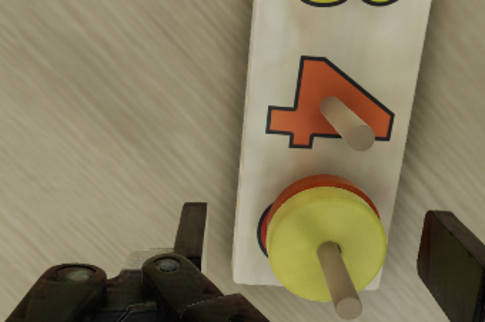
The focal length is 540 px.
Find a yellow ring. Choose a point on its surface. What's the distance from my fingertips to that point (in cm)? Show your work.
Where the fingertips would meet: pixel (310, 225), depth: about 17.0 cm
Yellow ring: pixel (364, 238), depth: about 16.5 cm
Ahead = object depth - fingertip depth = 16.5 - 17.0 = -0.5 cm
Right of the fingertips: about 1.6 cm
Down from the fingertips: about 0.4 cm
Total distance = sqrt(ahead^2 + right^2 + down^2) = sqrt((-0.5)^2 + 1.6^2 + 0.4^2) = 1.7 cm
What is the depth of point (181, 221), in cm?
14.7
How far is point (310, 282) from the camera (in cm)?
17.0
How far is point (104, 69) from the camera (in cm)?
18.2
